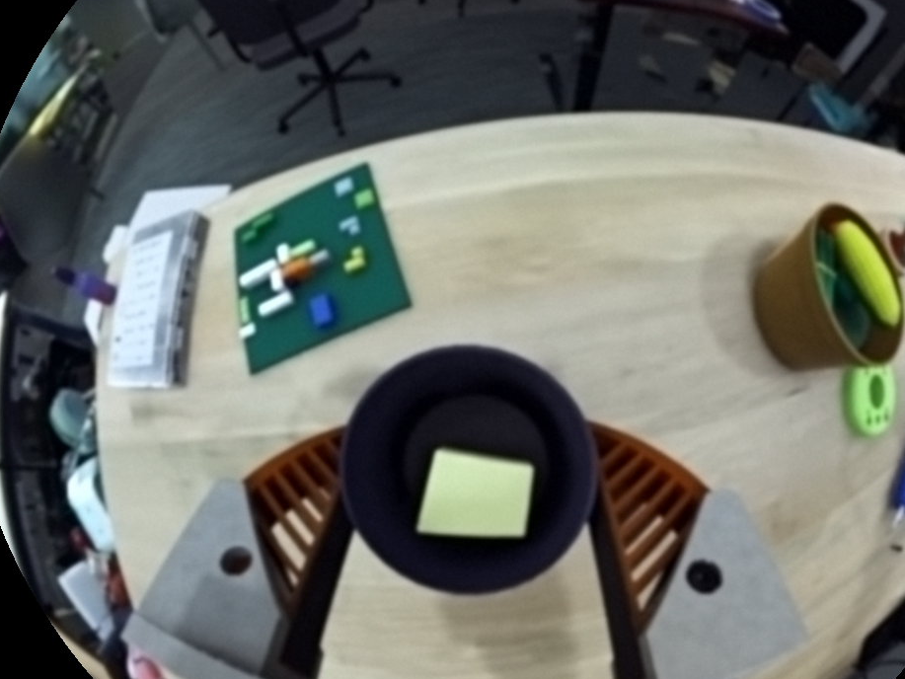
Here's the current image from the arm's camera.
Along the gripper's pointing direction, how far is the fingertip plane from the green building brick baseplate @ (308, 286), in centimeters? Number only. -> 17.5
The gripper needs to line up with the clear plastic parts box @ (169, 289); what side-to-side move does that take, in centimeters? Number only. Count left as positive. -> 31.3
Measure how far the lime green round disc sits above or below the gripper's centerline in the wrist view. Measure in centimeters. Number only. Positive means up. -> -7.8
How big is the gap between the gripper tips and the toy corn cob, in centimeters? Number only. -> 28.7
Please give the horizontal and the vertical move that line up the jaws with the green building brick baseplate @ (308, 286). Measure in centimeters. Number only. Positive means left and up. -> 15.0, 1.3
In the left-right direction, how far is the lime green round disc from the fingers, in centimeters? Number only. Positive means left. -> -39.0
